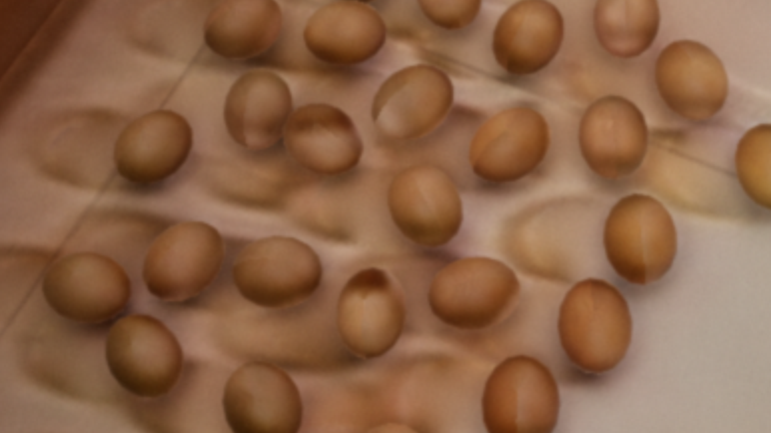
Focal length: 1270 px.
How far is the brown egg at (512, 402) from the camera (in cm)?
68.5
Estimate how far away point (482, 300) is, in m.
0.707
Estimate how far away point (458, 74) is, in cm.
81.8
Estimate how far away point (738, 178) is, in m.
0.741
